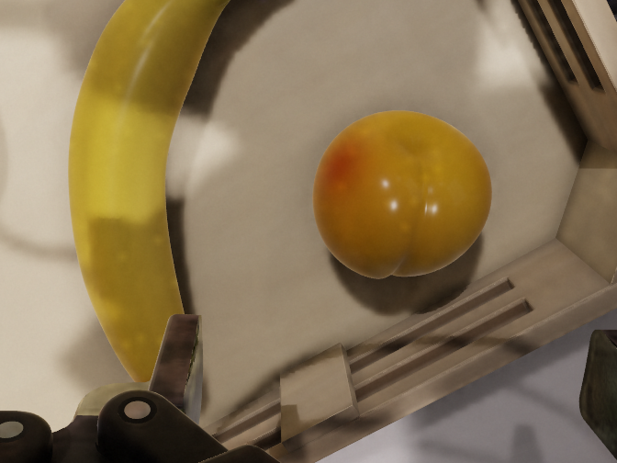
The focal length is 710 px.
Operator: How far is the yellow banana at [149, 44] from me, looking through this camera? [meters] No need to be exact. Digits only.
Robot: 0.23
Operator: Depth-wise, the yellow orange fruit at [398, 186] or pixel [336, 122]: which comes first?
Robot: yellow orange fruit at [398, 186]
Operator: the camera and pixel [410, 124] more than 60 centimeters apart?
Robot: No.
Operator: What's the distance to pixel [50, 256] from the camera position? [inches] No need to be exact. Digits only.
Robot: 11
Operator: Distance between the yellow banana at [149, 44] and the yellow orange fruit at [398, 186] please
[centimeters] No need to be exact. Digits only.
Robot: 9
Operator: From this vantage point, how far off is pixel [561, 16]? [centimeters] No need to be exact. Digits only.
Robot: 24
